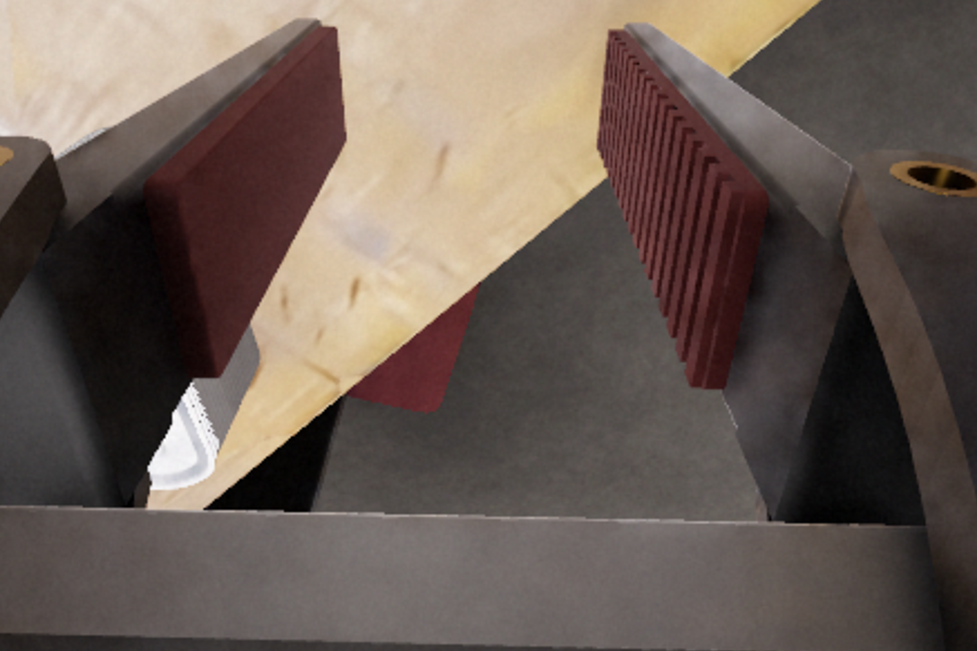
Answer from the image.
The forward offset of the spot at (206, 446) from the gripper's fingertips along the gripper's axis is 2.4 centimetres.
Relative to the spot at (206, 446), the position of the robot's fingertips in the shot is higher.
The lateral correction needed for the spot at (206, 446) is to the left.
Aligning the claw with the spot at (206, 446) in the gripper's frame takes 7.8 centimetres left and 11.2 centimetres down.
